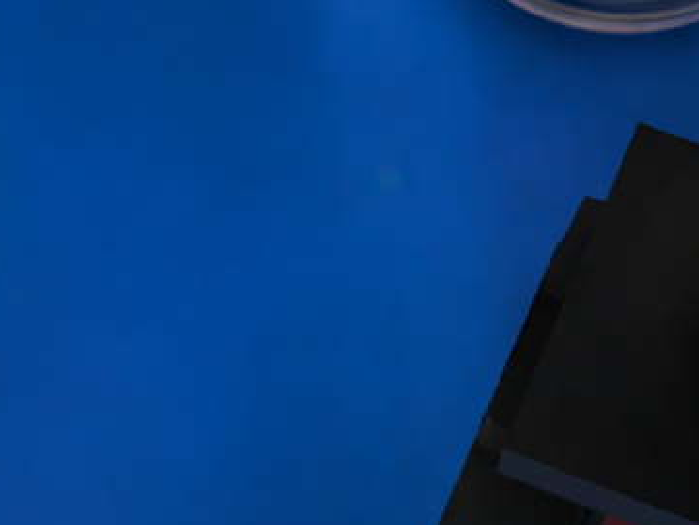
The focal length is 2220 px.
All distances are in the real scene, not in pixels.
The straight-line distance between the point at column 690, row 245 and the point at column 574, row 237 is 0.027 metres.
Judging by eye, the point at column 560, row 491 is 0.301 metres from the camera.
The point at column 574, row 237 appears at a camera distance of 0.346 metres.
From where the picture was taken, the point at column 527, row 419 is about 0.302 metres away.
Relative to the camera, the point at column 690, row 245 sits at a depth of 0.324 metres.
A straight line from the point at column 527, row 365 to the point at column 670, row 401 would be 0.034 metres long.
